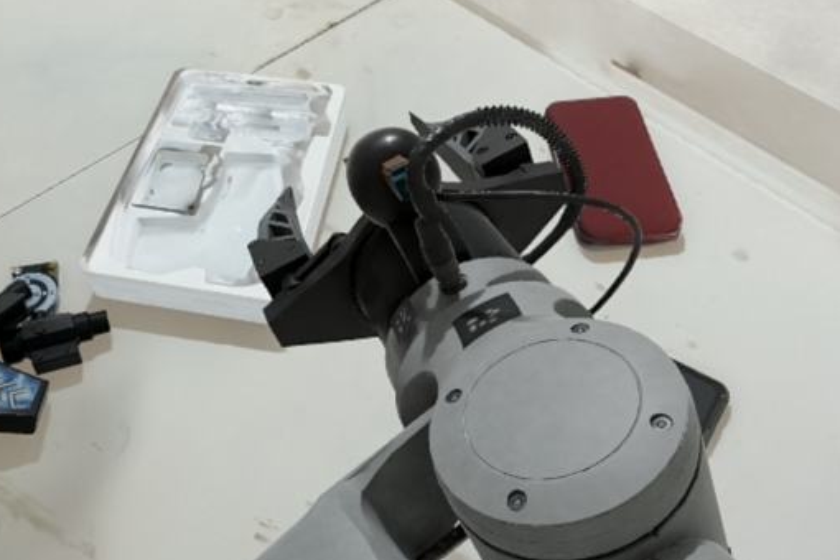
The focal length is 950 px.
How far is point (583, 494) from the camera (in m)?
0.246
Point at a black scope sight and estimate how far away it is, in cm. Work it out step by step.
Location: (55, 350)
Edges: (0, 352), (109, 324)
Span in the image = √((109 - 0)² + (352 - 324)²) = 113 px
Actual span ≈ 7.6 cm
Distance = focal length · actual span / span in the image = 950 · 7.6 / 113 = 63.9 cm
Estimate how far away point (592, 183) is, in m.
0.751
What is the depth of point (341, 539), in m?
0.292
